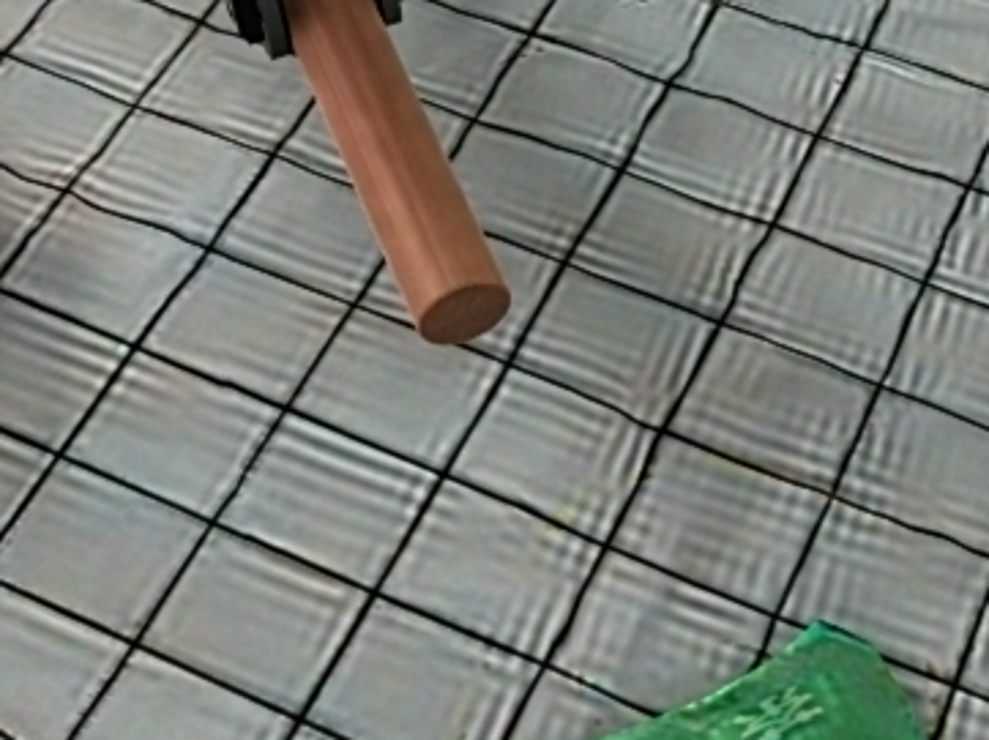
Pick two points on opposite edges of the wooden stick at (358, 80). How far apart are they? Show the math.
Real size ~ 2.5 cm
Edges: (317, 100), (401, 60)
Size in pixels = sqrt((401 - 317)**2 + (100 - 60)**2) = 93 px
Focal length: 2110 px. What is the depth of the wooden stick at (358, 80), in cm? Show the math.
Distance = focal length * real size / size in pixels = 2110 * 2.5 / 93 = 56.7 cm
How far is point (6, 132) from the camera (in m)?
0.63
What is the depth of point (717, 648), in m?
0.53
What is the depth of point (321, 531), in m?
0.55
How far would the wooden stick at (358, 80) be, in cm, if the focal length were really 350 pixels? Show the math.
Distance = focal length * real size / size in pixels = 350 * 2.5 / 93 = 9.4 cm
